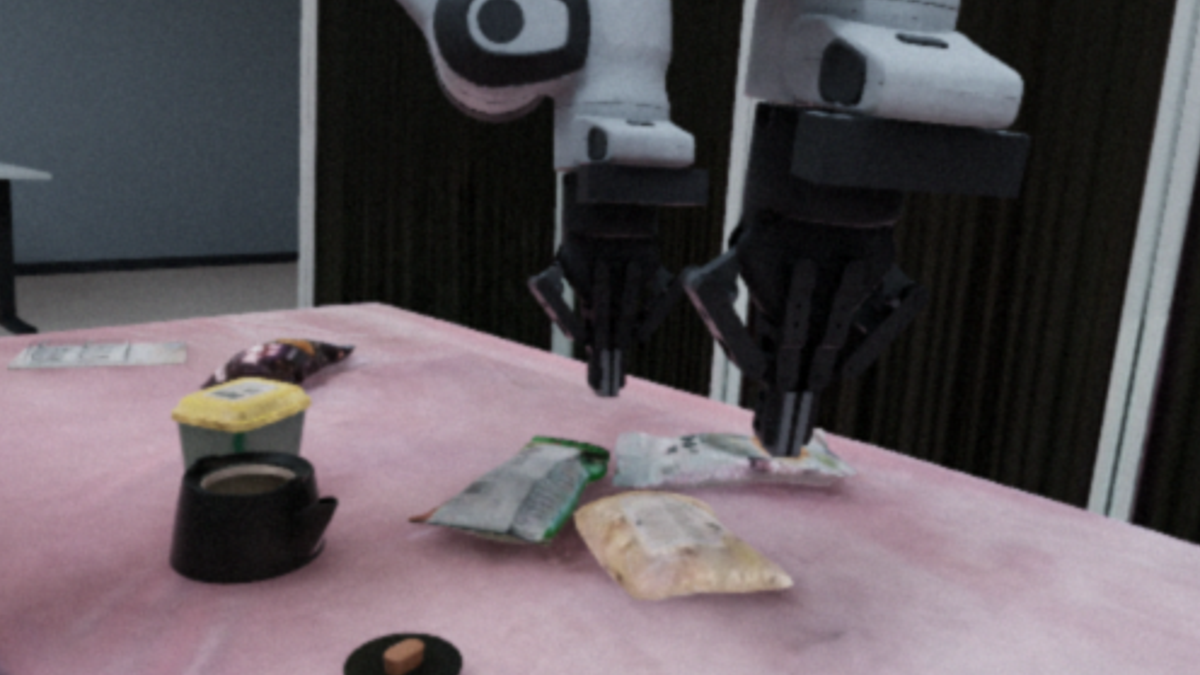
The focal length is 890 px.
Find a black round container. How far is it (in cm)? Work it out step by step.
Location: (216, 543)
Endpoints: (176, 508), (326, 529)
Apparent span = sqrt((326 - 176)**2 + (529 - 508)**2) = 151 px
Actual span ~ 9.3 cm
Depth = focal length * actual span / apparent span = 890 * 9.3 / 151 = 54.8 cm
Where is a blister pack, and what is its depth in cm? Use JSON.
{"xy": [122, 352], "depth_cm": 102.6}
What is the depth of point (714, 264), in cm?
42.0
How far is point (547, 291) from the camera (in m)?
0.67
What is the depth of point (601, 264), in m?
0.67
